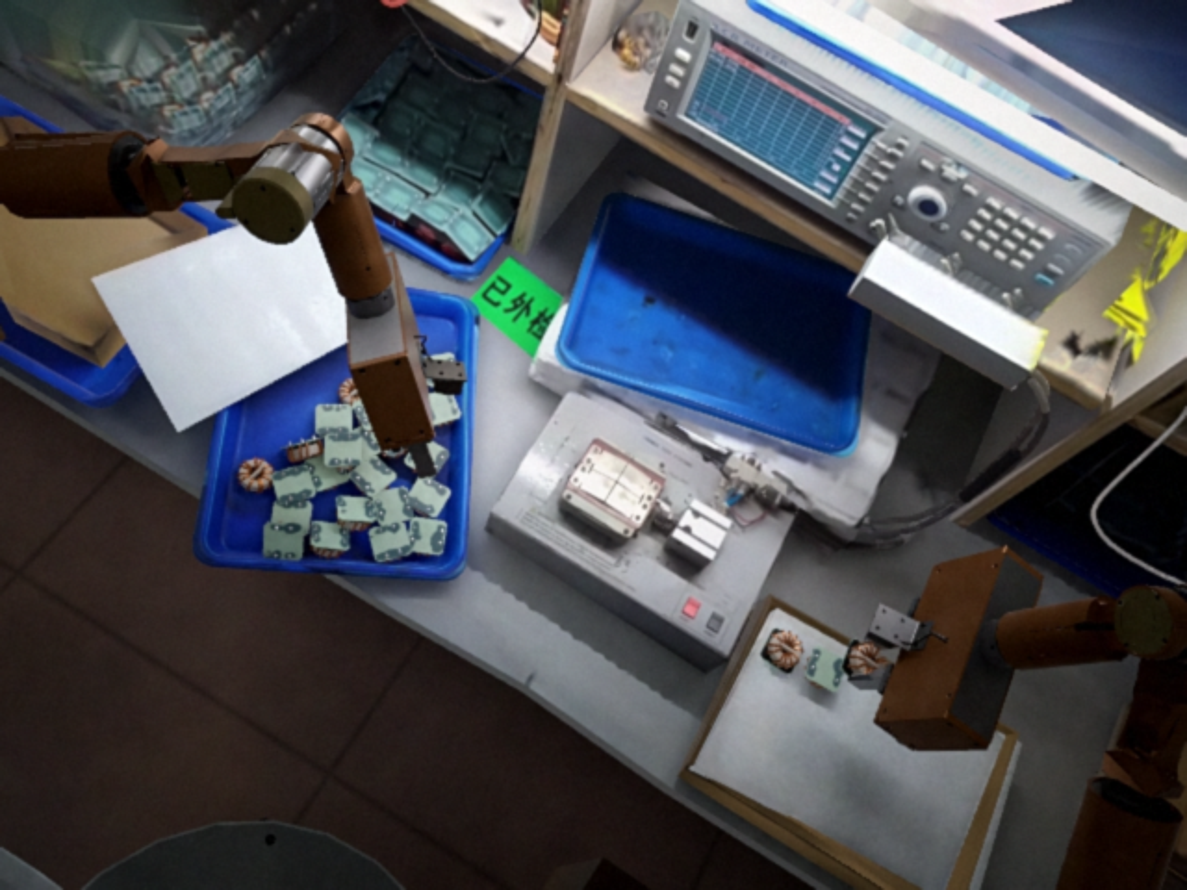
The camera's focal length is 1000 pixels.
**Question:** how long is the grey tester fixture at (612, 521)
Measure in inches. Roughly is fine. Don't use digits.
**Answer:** eleven inches

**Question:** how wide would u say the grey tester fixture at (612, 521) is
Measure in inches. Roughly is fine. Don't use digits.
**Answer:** eight inches

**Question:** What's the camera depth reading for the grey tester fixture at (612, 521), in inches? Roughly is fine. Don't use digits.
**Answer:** thirty-eight inches

